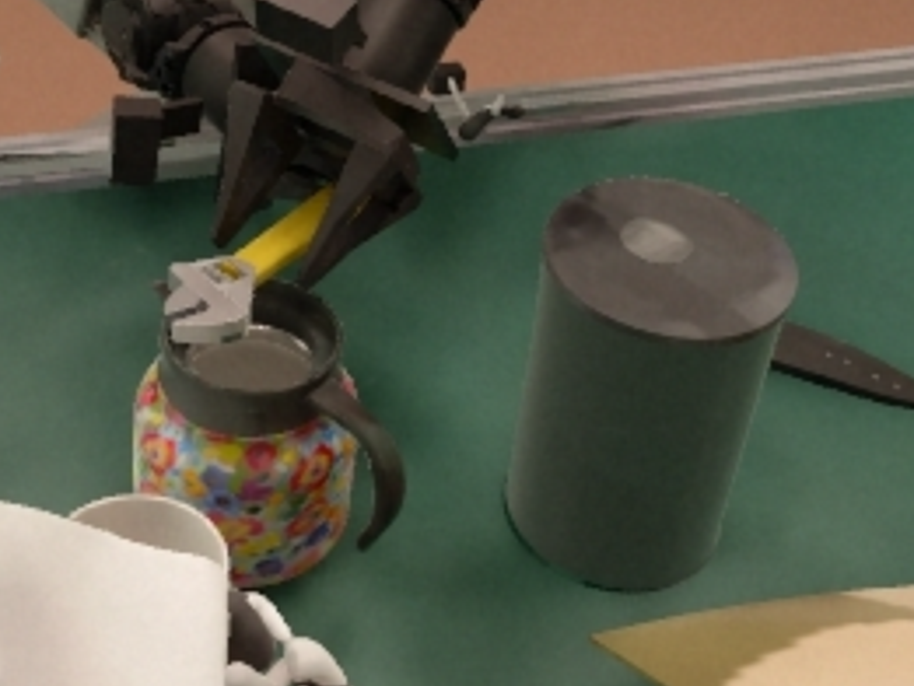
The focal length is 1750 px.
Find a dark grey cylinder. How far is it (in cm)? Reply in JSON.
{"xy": [590, 516], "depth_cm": 91.1}
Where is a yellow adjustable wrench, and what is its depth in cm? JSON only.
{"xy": [197, 316], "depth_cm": 79.2}
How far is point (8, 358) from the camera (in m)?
1.02
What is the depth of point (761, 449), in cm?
104.4
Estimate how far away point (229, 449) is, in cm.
85.6
